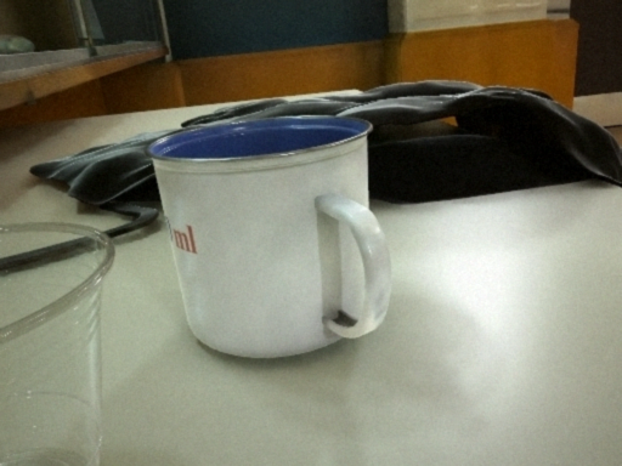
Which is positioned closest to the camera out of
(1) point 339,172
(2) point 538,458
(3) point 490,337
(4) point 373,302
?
(2) point 538,458

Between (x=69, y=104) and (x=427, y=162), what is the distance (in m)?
1.651

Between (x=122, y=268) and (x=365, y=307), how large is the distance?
8.03 inches

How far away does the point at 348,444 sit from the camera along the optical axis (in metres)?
0.185

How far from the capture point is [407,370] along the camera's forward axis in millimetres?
221

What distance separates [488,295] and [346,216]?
11.4 centimetres

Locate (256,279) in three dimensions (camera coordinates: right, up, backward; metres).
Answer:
(-0.021, -0.018, -0.219)

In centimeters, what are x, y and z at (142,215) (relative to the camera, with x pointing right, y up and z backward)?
(-12.6, 1.3, -42.1)

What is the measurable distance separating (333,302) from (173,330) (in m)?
0.086

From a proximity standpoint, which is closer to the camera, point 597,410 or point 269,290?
point 597,410

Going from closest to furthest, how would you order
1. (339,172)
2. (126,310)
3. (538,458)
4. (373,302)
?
(538,458) → (373,302) → (339,172) → (126,310)

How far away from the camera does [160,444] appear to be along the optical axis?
0.193m

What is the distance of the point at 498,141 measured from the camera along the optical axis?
0.466 metres

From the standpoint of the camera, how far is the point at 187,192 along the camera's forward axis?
0.214m

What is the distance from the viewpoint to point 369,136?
0.699 meters

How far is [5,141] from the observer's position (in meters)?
0.952

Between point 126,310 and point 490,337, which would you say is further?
point 126,310

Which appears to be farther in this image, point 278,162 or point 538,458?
point 278,162

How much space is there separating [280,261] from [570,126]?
1.009 ft

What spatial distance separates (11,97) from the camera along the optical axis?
1.957 feet

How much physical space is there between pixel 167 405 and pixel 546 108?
34.0 cm

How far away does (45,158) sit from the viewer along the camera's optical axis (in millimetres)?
758

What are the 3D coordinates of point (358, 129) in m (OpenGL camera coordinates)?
(0.022, 0.047, -0.254)
